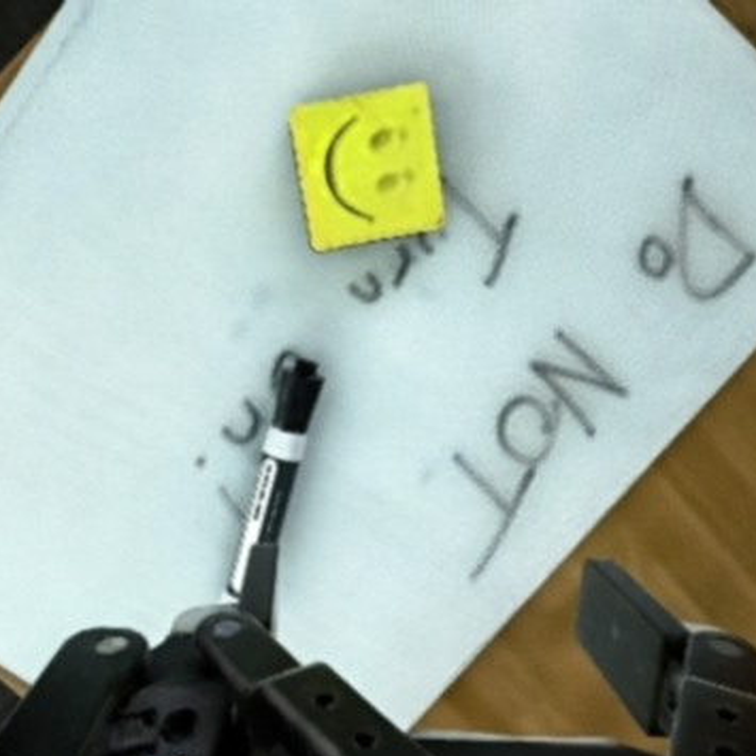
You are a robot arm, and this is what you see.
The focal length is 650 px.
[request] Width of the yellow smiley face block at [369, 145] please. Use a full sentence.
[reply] For the yellow smiley face block at [369, 145], the width is 51 mm.
